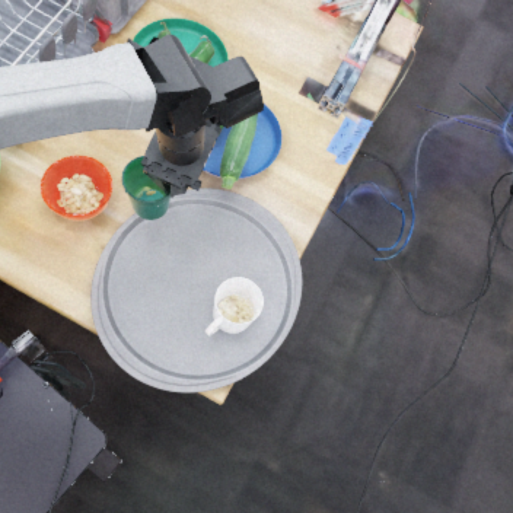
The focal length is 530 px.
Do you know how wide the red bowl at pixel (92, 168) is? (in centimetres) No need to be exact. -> Close to 11 centimeters.
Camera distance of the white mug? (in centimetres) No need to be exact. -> 83 centimeters.
